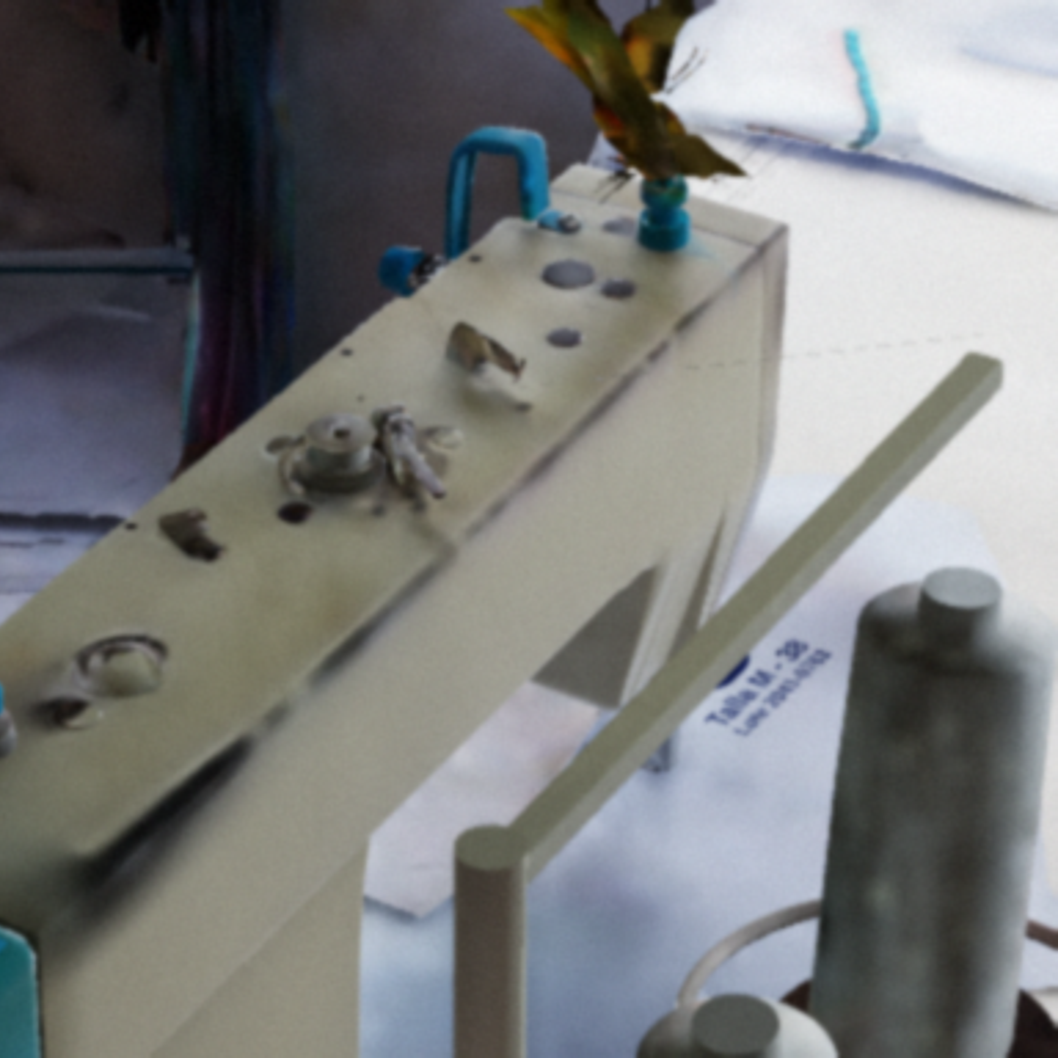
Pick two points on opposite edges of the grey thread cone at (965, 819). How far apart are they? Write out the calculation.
True size ≈ 5.3 cm
Endpoints: (832, 804), (1038, 828)
Apparent size = sqrt((1038 - 832)^2 + (828 - 804)^2) = 207 px
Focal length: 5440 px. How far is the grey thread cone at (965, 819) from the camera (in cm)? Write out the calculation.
Depth = focal length * true size / apparent size = 5440 * 5.3 / 207 = 139.3 cm
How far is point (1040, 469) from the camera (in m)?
2.104
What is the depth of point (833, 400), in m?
2.146
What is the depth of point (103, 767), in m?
1.571
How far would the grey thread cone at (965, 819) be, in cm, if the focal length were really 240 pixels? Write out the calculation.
Depth = focal length * true size / apparent size = 240 * 5.3 / 207 = 6.1 cm
